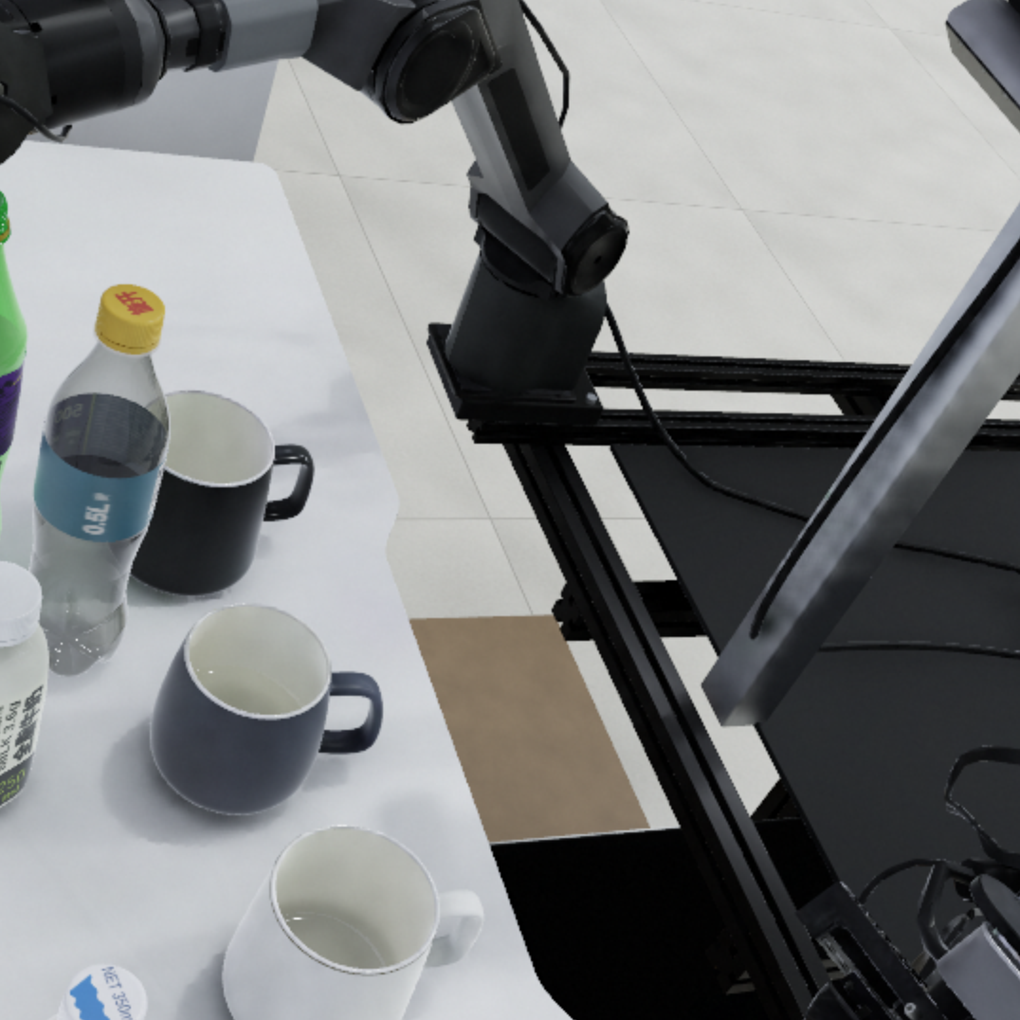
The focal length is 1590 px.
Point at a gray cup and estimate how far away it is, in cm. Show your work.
Location: (266, 721)
Opposite edges: (189, 799), (320, 639)
Apparent size = sqrt((320 - 189)**2 + (799 - 639)**2) = 207 px
Actual size ~ 11.0 cm
Depth = focal length * actual size / apparent size = 1590 * 11.0 / 207 = 84.5 cm
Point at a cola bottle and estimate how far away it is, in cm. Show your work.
Location: (107, 522)
Opposite edges: (34, 490), (151, 517)
Apparent size = sqrt((151 - 34)**2 + (517 - 490)**2) = 120 px
Actual size ~ 6.0 cm
Depth = focal length * actual size / apparent size = 1590 * 6.0 / 120 = 79.5 cm
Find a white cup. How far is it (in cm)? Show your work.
Location: (306, 967)
Opposite edges: (256, 895), (409, 999)
Apparent size = sqrt((409 - 256)**2 + (999 - 895)**2) = 185 px
Actual size ~ 8.8 cm
Depth = focal length * actual size / apparent size = 1590 * 8.8 / 185 = 75.6 cm
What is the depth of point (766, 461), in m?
1.218
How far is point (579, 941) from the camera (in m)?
1.252
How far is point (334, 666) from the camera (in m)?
0.959
